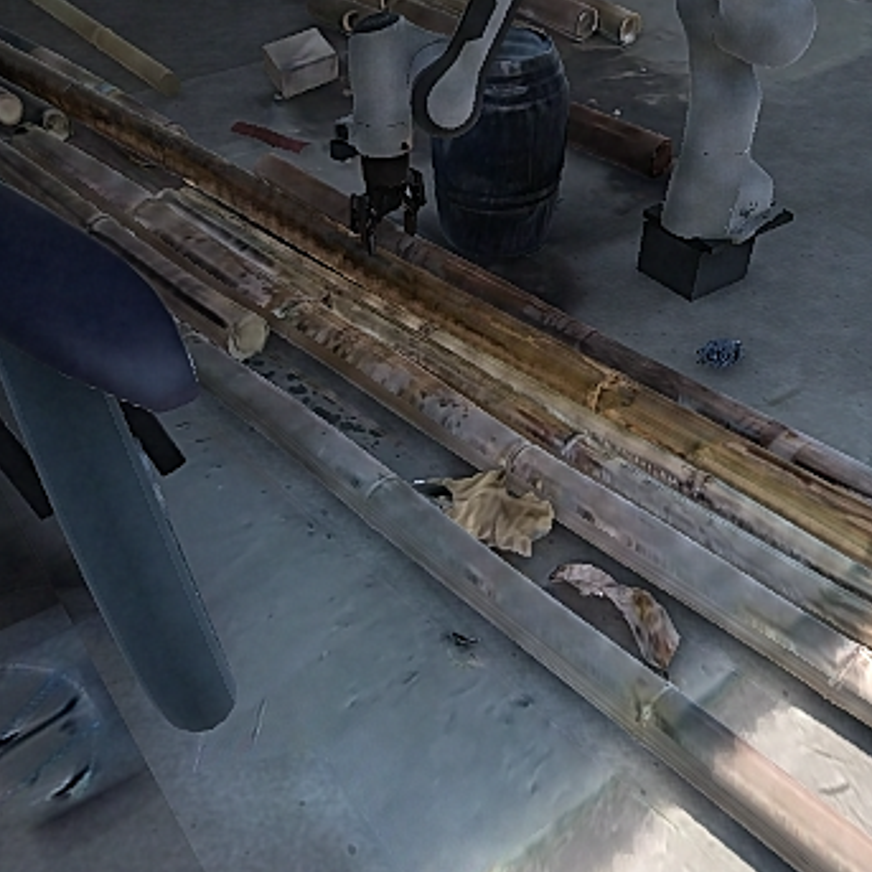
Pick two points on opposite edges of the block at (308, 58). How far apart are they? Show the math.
Actual span: about 17.3 cm
Endpoints: (269, 73), (332, 50)
Span in the image = sqrt((332 - 269)^2 + (73 - 50)^2) = 67 px
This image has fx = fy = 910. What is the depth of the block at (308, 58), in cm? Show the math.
Distance from the camera = focal length * actual span / span in the image = 910 * 17.3 / 67 = 235.0 cm
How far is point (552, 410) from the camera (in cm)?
135.9
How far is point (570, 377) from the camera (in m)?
1.350
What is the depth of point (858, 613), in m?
1.063
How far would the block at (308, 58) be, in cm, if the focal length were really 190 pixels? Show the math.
Distance from the camera = focal length * actual span / span in the image = 190 * 17.3 / 67 = 49.1 cm
